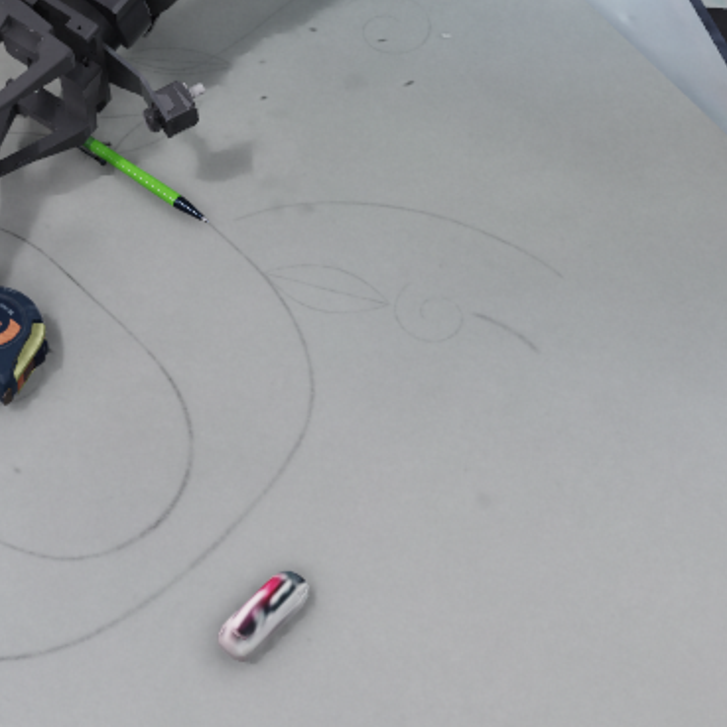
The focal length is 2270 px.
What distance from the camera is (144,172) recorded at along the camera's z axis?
5.219 ft

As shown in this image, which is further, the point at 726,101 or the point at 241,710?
the point at 726,101

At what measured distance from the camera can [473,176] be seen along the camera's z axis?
5.305 feet

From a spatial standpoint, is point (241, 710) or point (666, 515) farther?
point (666, 515)

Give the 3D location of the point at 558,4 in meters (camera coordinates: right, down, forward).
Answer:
(0.148, -0.272, 1.721)

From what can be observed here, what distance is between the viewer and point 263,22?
169.3cm

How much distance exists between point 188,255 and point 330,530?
240 millimetres

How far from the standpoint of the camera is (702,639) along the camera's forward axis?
4.623 ft

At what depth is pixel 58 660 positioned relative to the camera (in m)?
1.376

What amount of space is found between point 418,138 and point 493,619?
0.394 metres

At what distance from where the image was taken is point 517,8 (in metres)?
1.716

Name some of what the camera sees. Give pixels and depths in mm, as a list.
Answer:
- green pen (152, 184): 1585 mm

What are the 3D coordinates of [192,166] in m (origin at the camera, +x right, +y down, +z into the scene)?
(-0.121, -0.140, 1.608)

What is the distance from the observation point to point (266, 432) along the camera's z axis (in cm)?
148.0

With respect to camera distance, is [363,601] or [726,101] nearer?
[363,601]

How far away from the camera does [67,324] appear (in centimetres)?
152.2

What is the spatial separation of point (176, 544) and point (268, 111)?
0.369 meters

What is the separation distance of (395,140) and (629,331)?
0.228 metres
